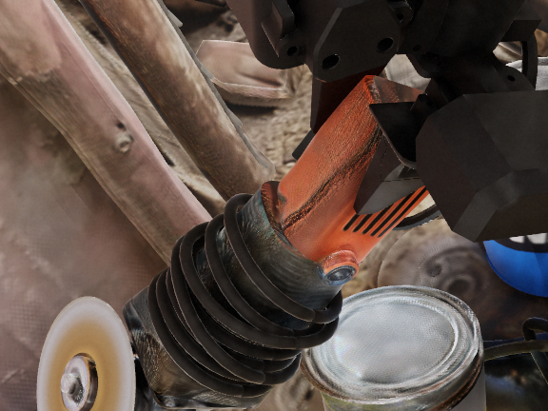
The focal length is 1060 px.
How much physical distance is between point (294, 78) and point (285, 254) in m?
0.446

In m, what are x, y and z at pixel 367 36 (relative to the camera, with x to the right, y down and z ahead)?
(0.028, -0.051, 0.321)

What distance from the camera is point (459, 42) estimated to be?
36.5 centimetres

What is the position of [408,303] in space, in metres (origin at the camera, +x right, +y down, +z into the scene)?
(0.075, 0.054, 0.591)

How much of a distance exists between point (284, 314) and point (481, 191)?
173 mm

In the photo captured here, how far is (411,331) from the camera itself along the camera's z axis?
1.867 feet

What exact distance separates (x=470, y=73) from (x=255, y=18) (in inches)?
3.13

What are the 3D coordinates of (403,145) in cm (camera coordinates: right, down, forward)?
(4.5, -2.1, 36.6)

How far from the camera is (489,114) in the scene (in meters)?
0.339

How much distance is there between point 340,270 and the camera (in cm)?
46.1

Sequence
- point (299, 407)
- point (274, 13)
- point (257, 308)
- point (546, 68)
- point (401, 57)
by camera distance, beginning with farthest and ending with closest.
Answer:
point (401, 57) > point (299, 407) > point (546, 68) > point (257, 308) > point (274, 13)

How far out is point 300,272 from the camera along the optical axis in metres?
0.462

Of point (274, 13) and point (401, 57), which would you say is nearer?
point (274, 13)

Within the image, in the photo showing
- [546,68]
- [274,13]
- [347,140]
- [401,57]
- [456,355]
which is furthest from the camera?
[401,57]

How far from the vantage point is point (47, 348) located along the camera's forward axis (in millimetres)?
547

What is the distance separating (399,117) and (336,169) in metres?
0.068

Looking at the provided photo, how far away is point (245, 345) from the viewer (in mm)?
477

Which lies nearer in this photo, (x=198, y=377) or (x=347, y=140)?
(x=347, y=140)

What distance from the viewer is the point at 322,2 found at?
31.4 centimetres

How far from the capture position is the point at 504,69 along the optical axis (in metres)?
0.382

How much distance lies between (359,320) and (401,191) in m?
0.176

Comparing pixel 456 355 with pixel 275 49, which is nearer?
pixel 275 49
